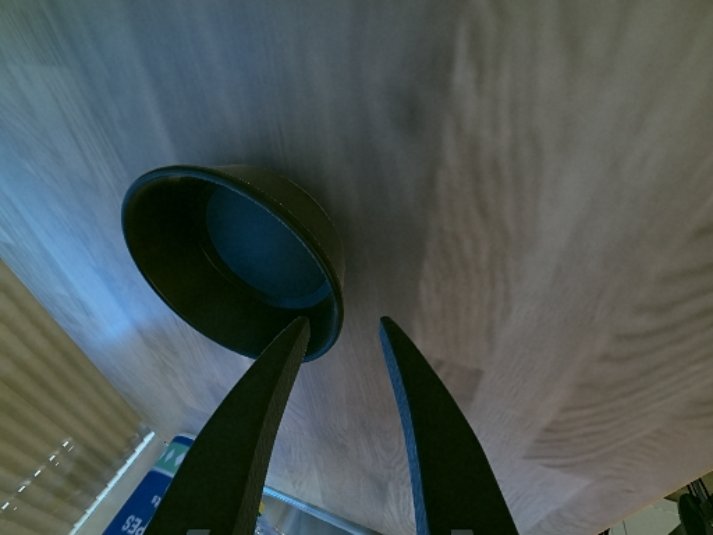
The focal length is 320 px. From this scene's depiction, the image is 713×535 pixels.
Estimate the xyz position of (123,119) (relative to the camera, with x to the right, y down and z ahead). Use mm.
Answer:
(-132, -84, 181)

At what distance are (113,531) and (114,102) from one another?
0.544 meters

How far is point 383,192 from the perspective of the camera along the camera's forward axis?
0.516 feet

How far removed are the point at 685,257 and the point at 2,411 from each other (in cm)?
68.5

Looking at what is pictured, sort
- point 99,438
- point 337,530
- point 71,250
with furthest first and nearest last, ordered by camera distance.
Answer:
point 337,530
point 99,438
point 71,250

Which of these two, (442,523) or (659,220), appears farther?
(659,220)

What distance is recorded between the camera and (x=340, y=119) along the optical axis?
0.467 ft

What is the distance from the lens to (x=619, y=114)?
11.1 cm

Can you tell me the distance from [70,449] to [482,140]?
2.362 ft

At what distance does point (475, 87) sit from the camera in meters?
0.119

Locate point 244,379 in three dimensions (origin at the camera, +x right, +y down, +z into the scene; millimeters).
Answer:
(-39, 39, 113)

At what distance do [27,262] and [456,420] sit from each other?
17.59 inches

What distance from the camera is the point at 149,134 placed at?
182 mm

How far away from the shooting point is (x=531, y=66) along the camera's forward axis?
111mm

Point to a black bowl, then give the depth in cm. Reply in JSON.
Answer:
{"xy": [245, 273], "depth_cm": 22.0}

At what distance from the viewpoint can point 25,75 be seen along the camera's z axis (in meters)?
0.185

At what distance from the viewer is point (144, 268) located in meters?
0.187

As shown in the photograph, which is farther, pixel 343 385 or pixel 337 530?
pixel 337 530
